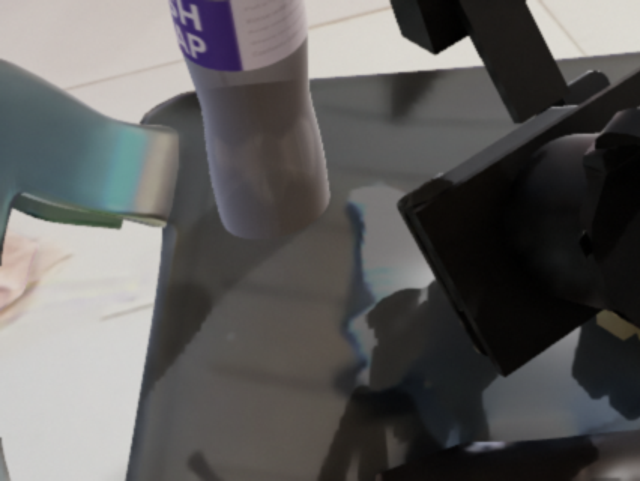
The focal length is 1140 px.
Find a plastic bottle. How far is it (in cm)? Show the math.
Position in the image: (253, 139)
Opposite edges: (202, 121), (312, 108)
Size in pixels = √((312 - 202)² + (121 - 108)²) = 111 px
Real size ≈ 5.0 cm
Distance = focal length · real size / size in pixels = 1140 · 5.0 / 111 = 51.4 cm
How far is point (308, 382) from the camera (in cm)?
49.7
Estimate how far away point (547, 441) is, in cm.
46.0
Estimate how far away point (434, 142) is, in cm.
60.4
